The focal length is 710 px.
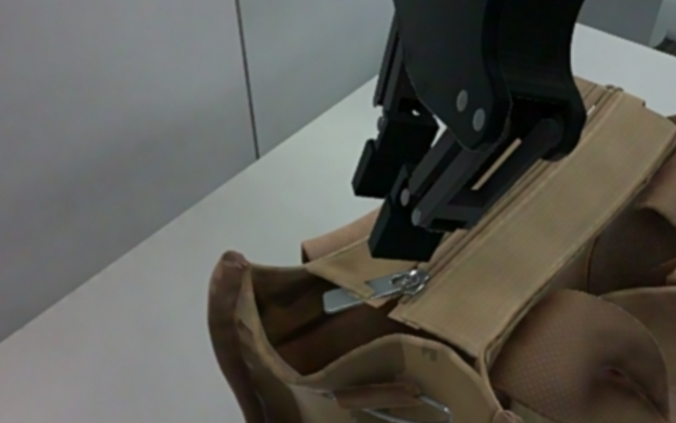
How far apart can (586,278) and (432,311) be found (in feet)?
0.426

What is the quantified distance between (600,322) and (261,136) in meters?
0.426

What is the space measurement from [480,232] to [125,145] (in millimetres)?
332

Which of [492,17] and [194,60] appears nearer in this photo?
[492,17]

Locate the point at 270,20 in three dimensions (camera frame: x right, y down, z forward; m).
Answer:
(-0.054, -0.154, 0.575)

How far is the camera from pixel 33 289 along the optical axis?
524mm

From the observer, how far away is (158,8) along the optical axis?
1.600 feet

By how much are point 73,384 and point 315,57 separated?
347mm

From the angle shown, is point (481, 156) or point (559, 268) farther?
point (559, 268)

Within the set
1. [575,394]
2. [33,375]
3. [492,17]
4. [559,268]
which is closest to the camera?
[492,17]

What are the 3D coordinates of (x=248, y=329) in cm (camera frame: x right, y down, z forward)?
(-3.6, 4.7, 28.4)

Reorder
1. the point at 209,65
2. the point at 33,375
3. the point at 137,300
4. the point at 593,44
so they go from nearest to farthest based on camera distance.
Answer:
the point at 33,375 → the point at 137,300 → the point at 209,65 → the point at 593,44

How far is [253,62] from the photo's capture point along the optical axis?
0.581 meters

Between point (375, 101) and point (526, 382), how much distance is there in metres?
0.106

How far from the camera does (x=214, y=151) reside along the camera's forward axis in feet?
1.956

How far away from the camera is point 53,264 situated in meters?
0.526

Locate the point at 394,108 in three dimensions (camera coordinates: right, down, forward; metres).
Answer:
(0.017, -0.032, 0.219)

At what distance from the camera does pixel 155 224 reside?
23.04 inches

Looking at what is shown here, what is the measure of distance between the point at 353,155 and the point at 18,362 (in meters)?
0.306

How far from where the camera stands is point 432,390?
0.779 feet

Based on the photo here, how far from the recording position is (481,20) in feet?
0.520

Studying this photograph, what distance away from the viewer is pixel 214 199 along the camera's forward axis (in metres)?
0.579

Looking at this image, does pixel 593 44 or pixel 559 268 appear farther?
pixel 593 44
